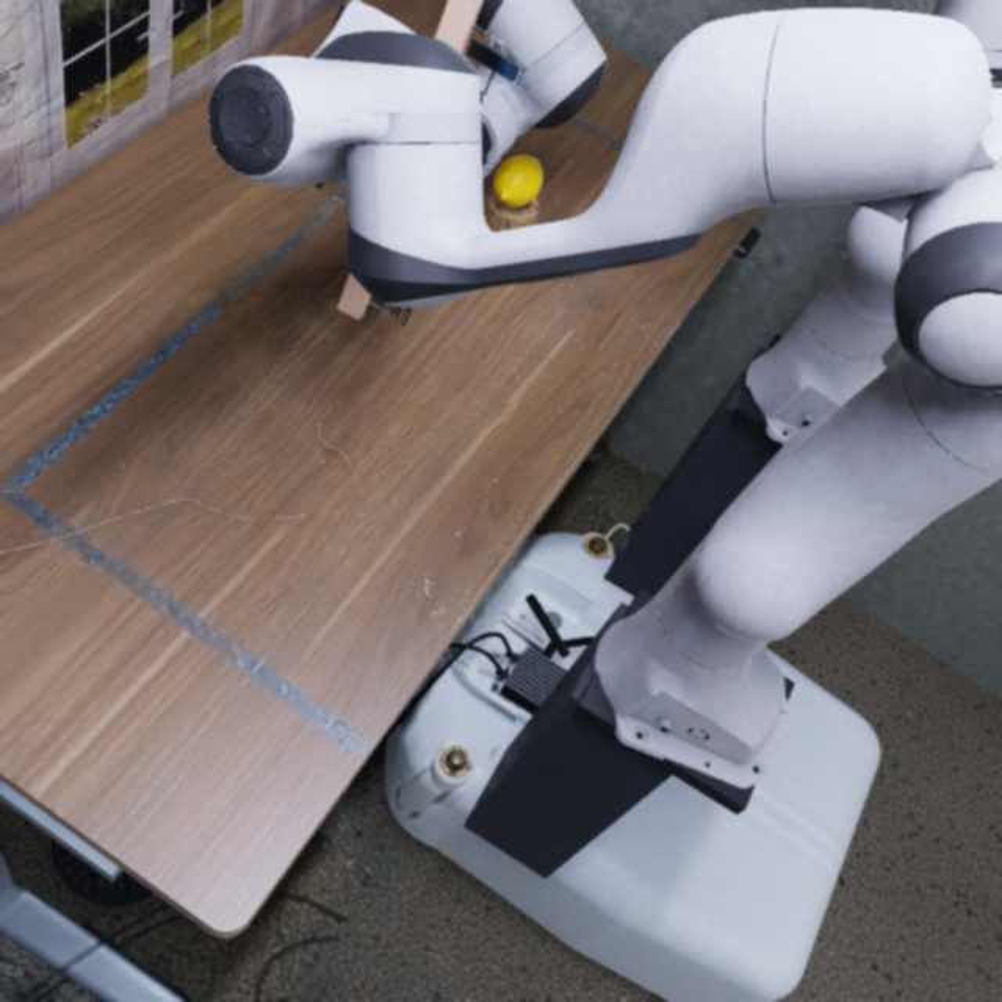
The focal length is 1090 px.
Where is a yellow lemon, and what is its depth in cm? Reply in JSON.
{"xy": [514, 185], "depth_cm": 135.4}
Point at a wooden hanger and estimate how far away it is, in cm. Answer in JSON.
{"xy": [454, 33], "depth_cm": 96.6}
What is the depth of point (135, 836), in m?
0.977
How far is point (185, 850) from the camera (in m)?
0.982
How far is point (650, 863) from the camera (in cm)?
160.8
